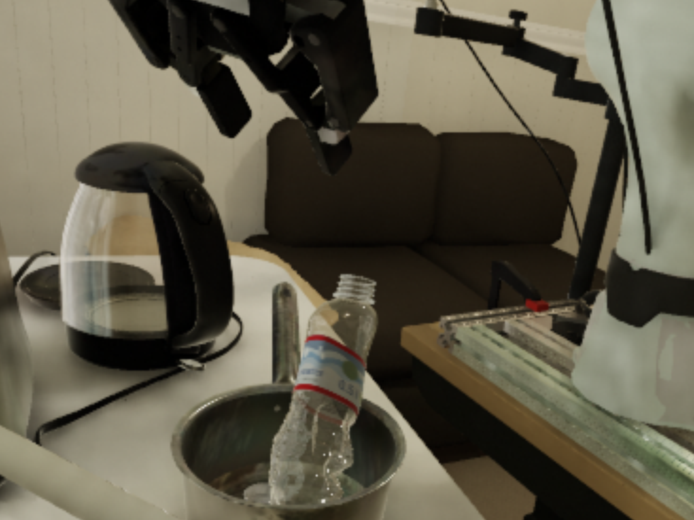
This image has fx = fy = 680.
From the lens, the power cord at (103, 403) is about 628 mm away.
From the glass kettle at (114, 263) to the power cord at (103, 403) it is 130 mm.
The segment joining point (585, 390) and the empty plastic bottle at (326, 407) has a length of 304 mm.
